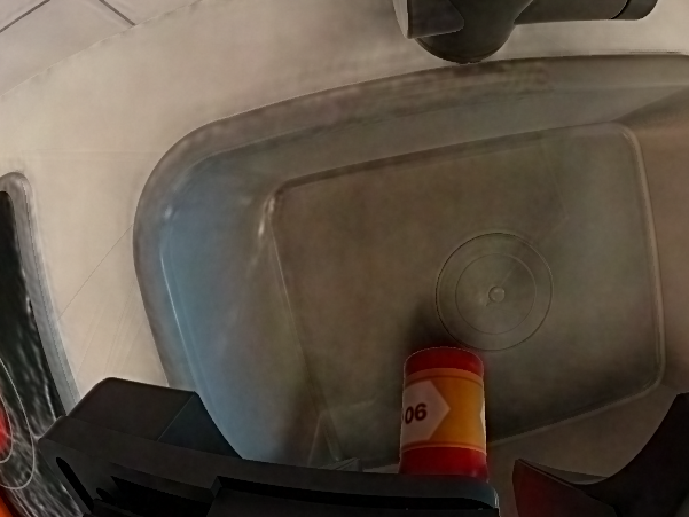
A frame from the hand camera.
(1) Camera-wise, the point at <192, 193> or the point at <484, 38>, which is closer?
Solution: point at <484, 38>
(2) Tell me which of the point at <624, 286> and the point at <331, 467> sits nearer to the lens.
Solution: point at <331, 467>
(3) What distance is the point at <342, 353> from the camera at, in inches? Round it.
Solution: 8
(4) Guess how far the point at <495, 347> is from the lens. Measure in inches. Round it.
Solution: 7
